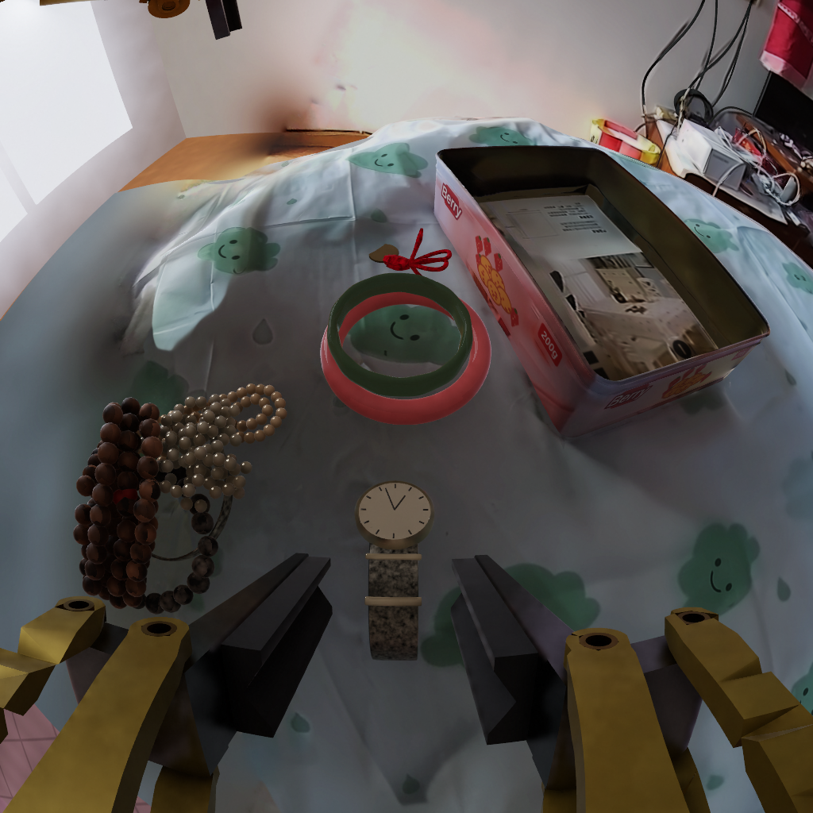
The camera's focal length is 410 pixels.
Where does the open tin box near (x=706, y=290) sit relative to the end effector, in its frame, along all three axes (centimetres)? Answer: 20.2 right, then 14.4 up, then 7.1 forward
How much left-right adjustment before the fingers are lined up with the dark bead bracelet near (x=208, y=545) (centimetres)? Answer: 7.3 left
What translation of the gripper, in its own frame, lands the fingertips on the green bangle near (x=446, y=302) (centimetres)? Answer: 2.5 right, then 11.9 up, then 6.4 forward
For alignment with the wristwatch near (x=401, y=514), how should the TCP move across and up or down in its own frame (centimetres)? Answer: 0.3 right, then 2.4 up
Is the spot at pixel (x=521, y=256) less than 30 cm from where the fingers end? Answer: yes
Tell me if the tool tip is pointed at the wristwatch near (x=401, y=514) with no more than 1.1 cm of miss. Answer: no
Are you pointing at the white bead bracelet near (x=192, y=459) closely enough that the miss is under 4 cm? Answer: no
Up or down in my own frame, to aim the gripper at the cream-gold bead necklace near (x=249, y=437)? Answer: up
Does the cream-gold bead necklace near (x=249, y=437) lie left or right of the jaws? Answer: left
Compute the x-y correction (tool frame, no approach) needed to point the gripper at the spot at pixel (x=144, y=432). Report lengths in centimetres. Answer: 10.1 left, then 5.0 up
